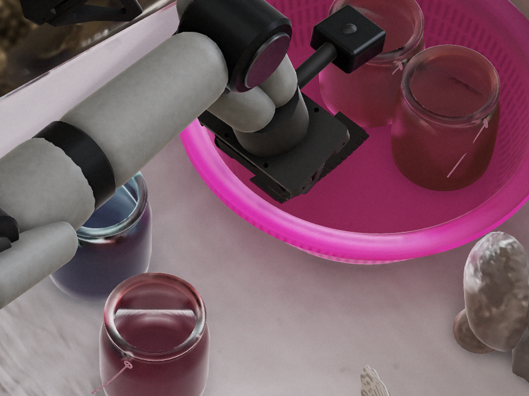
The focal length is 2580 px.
How much jaw opening does the red glass jar at (449, 86) require? Answer in m.
0.08
Figure out the length of the red glass jar at (449, 86). Answer in m.
0.12
